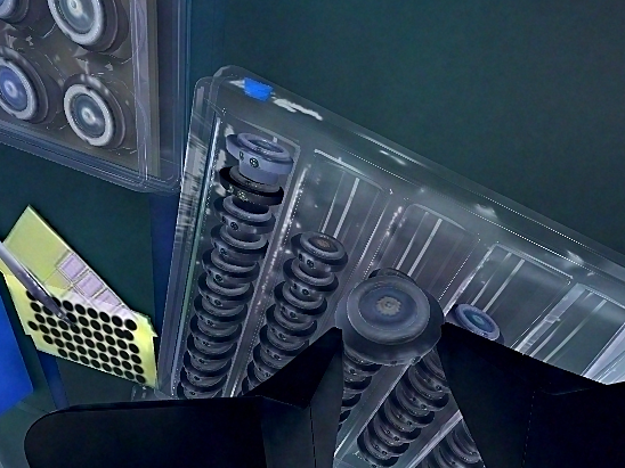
pixel <287, 18> distance from lens: 18.5 centimetres
true distance the black dot sticker sheet at pixel <123, 347> to the dark round flanged component at pixel <381, 306>: 32.7 centimetres
distance camera to the dark round flanged component at pixel <381, 306>: 10.3 centimetres
how much farther the black dot sticker sheet at pixel <123, 347> is than pixel <354, 401>: 11.7 centimetres
camera depth of pixel <524, 131>: 15.5 centimetres
pixel <508, 399> distance from viewpoint: 5.7 centimetres
